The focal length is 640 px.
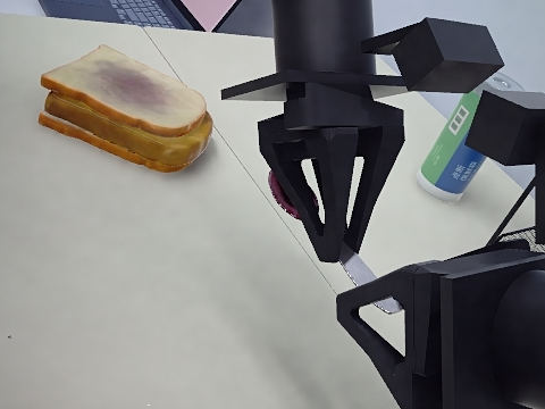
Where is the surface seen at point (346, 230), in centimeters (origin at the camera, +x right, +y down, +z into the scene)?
(4.4, 1.5, 38.0)

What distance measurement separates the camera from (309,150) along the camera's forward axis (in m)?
0.34

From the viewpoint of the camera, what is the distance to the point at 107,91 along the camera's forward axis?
62.1 cm

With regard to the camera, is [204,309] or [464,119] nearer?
[204,309]

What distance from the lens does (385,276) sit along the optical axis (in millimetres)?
289

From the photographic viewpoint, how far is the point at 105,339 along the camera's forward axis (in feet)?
1.48

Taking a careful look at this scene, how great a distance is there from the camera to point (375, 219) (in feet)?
2.23

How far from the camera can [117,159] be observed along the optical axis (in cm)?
61.3

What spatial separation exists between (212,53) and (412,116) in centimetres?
29.8

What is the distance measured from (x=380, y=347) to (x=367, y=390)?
19.9cm

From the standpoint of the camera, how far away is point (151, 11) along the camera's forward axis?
4.185 ft

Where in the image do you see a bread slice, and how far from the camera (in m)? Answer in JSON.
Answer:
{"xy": [124, 91], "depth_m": 0.632}

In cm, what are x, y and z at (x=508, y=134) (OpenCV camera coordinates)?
(9.2, -2.7, 24.8)

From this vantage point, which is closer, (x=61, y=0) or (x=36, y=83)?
(x=36, y=83)

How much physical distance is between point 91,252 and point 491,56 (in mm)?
342

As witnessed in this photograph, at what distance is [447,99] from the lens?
3.162 ft

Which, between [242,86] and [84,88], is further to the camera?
[84,88]

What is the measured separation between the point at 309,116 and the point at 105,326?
0.23 m
